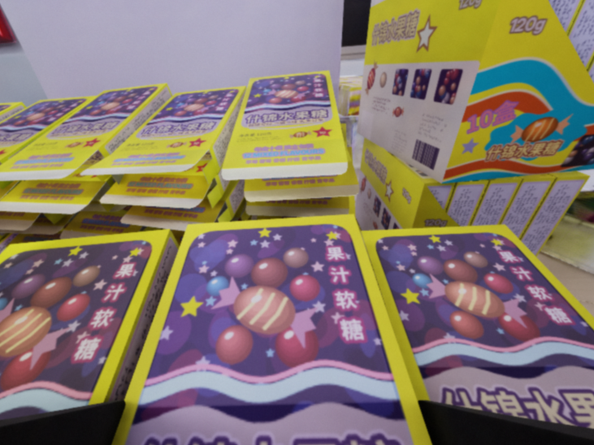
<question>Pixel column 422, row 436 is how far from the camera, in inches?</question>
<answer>2.9 in</answer>
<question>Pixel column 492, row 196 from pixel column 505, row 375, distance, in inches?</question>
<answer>7.2 in</answer>
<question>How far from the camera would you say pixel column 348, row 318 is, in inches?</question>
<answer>3.9 in</answer>
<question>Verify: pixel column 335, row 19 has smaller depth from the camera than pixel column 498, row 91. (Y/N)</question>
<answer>N</answer>
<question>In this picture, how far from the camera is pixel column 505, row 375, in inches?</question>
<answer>4.5 in</answer>
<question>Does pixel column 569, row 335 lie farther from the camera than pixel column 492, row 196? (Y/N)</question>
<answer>N</answer>
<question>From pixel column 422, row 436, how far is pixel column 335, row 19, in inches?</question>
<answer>16.8 in</answer>
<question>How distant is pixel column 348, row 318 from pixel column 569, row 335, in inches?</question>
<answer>4.4 in</answer>
